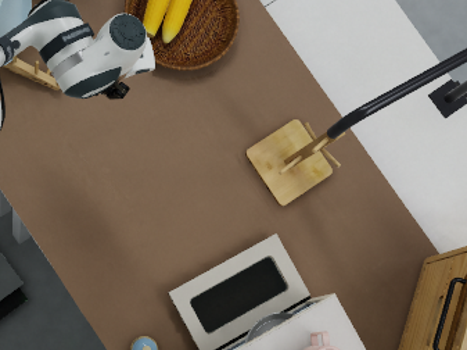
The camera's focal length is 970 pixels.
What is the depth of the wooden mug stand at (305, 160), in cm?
235.2
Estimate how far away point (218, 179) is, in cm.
233.4
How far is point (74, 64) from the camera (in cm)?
171.2
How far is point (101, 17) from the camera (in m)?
2.377
